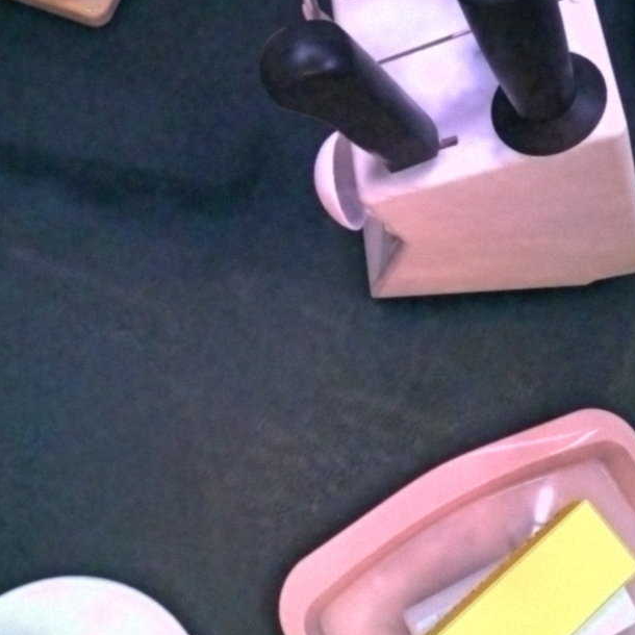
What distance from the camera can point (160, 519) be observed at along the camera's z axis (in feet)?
0.811

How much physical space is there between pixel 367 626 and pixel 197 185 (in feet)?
0.592

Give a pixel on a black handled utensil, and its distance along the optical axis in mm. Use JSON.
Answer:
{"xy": [528, 72], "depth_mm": 125}

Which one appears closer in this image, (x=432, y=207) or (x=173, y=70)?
(x=432, y=207)

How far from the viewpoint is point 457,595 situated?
0.767ft

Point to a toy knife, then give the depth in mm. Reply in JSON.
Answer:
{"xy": [357, 87], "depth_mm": 124}

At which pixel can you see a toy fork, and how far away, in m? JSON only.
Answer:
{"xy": [314, 14], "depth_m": 0.197}

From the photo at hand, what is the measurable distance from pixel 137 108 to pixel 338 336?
12.8 centimetres

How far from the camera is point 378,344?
0.884 ft

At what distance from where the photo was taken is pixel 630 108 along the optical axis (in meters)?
0.305

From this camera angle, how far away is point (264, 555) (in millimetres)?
248

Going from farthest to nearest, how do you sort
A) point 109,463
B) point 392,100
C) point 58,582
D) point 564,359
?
point 564,359 > point 109,463 > point 58,582 > point 392,100

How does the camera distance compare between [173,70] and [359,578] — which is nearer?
[359,578]

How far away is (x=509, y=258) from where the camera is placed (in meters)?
0.230

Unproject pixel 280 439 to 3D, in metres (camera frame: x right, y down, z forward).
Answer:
(-0.014, 0.046, 0.258)

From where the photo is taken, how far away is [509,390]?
27.0cm

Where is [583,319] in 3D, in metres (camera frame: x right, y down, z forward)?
(0.110, 0.001, 0.280)

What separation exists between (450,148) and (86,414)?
0.168m

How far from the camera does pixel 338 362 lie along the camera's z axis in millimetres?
266

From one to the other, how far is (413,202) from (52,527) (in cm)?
17.3
